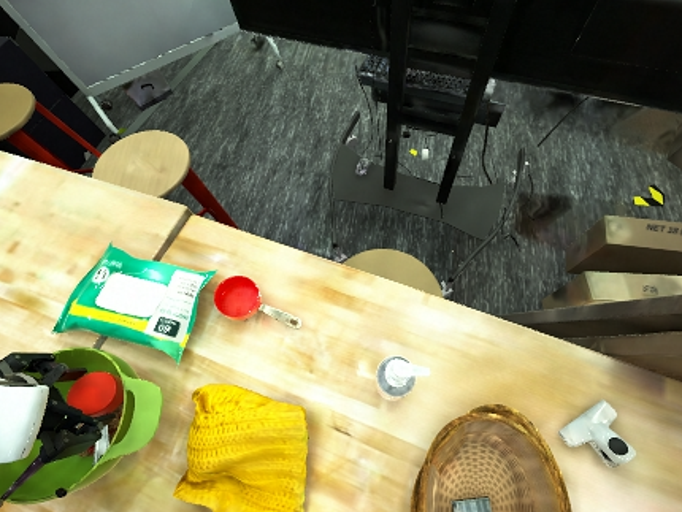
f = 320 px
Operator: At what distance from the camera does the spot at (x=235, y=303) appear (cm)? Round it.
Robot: 57cm
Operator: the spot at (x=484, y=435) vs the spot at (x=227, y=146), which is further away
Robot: The spot at (x=227, y=146)
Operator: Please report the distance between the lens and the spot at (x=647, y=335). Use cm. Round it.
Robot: 41cm
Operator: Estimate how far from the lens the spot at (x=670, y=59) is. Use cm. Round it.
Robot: 76cm
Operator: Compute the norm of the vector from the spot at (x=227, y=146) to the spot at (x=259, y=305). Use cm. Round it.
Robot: 183cm
